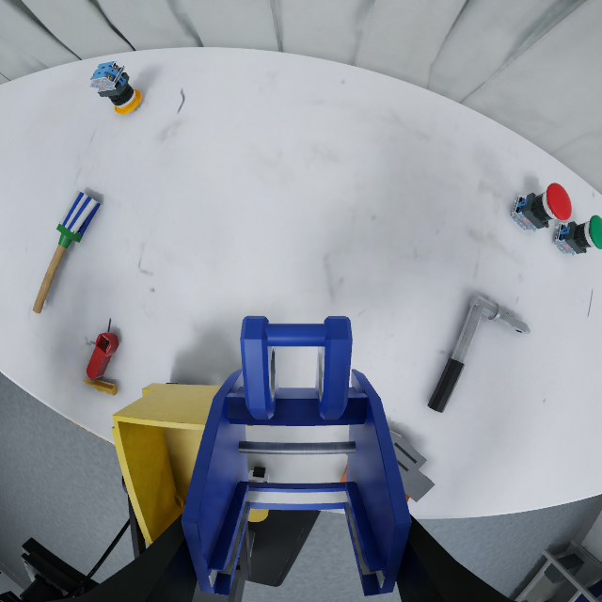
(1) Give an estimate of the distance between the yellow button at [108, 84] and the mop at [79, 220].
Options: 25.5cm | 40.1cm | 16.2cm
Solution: 16.2cm
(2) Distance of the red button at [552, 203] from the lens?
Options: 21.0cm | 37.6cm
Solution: 21.0cm
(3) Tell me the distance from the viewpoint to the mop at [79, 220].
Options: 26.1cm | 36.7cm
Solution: 26.1cm
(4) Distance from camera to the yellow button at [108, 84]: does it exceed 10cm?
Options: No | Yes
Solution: Yes
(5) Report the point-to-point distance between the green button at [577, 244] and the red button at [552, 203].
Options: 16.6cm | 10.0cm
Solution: 10.0cm
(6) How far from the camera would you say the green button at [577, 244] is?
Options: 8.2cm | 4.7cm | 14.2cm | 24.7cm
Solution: 24.7cm
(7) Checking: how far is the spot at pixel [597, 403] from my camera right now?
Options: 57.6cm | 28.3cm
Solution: 28.3cm
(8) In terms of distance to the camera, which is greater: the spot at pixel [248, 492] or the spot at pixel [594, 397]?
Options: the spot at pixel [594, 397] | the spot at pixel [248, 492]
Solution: the spot at pixel [594, 397]
